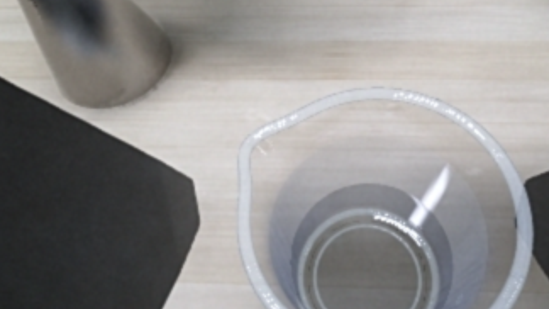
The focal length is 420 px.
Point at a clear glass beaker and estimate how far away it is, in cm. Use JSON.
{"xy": [370, 218], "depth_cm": 10.8}
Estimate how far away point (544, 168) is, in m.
0.14
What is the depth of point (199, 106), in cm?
15.5
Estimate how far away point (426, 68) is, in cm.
15.8
